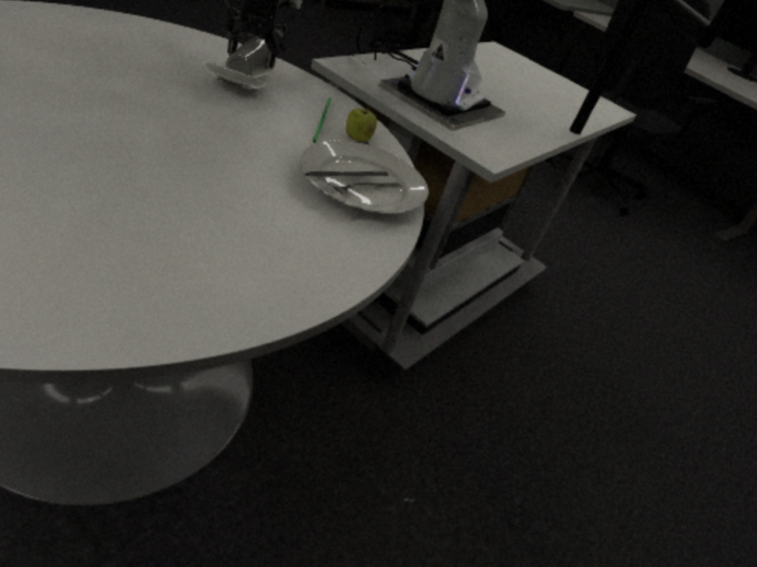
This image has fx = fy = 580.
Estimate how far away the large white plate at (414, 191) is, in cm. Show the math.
Actual span ≈ 25.4 cm
Opposite edges: (301, 155), (427, 197)
Apparent span = √((427 - 301)² + (197 - 155)²) = 133 px
Distance from the camera = focal length × actual span / apparent span = 580 × 25.4 / 133 = 110.8 cm
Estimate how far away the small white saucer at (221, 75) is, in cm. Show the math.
Actual span ≈ 12.5 cm
Opposite edges: (206, 68), (263, 87)
Apparent span = √((263 - 206)² + (87 - 68)²) = 60 px
Distance from the camera = focal length × actual span / apparent span = 580 × 12.5 / 60 = 120.8 cm
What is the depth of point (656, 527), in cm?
160.9
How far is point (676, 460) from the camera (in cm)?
183.2
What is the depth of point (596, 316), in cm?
234.3
